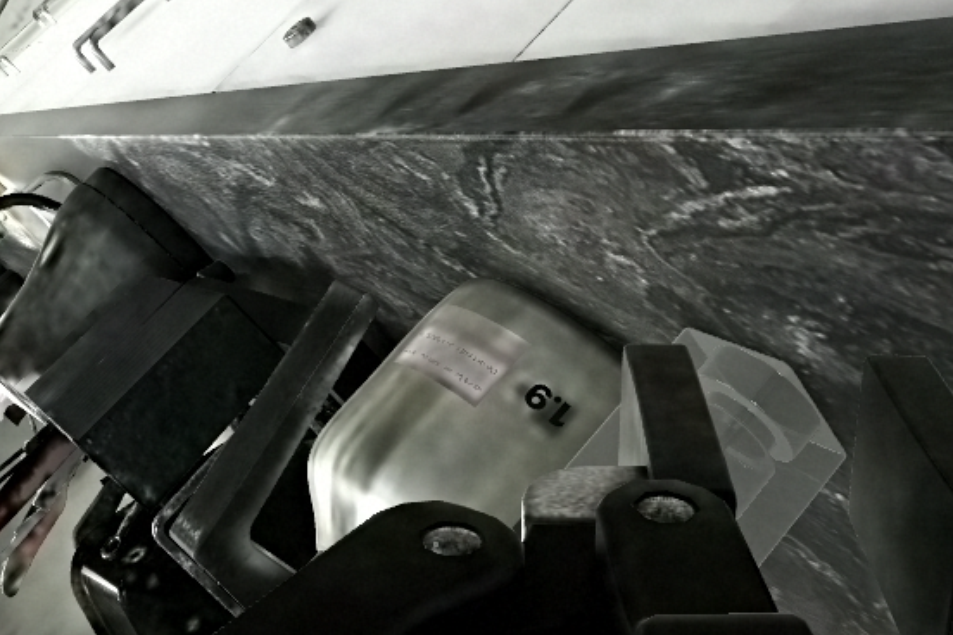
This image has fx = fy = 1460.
Depth of the spot at pixel (x=397, y=169) from the viewer?
~57.1 centimeters
what's the side-to-side gap from the fingers to the spot at pixel (x=397, y=169)
7.1 centimeters to the left
